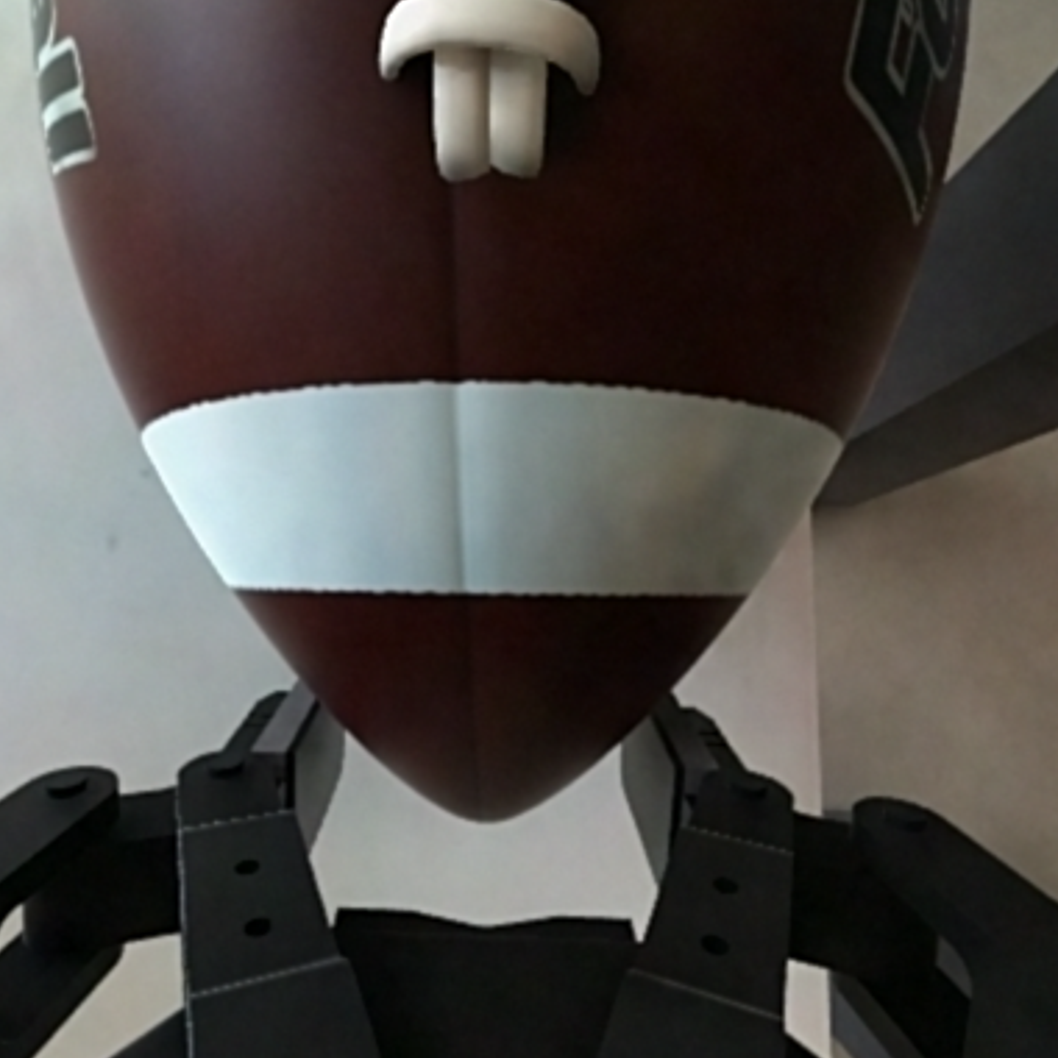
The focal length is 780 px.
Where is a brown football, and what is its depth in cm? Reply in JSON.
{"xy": [446, 151], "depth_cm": 7.3}
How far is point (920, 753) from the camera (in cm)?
92.5
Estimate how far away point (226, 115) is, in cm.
7.9
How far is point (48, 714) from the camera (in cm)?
23.3
